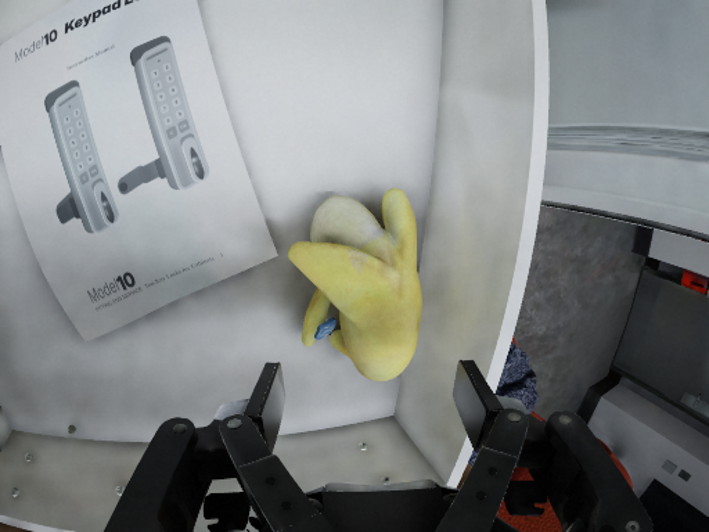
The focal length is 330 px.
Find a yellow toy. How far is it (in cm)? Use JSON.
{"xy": [371, 270], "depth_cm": 16.8}
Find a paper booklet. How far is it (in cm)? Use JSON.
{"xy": [112, 96], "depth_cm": 13.7}
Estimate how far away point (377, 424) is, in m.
0.272
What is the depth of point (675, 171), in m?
0.142
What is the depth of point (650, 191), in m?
0.164
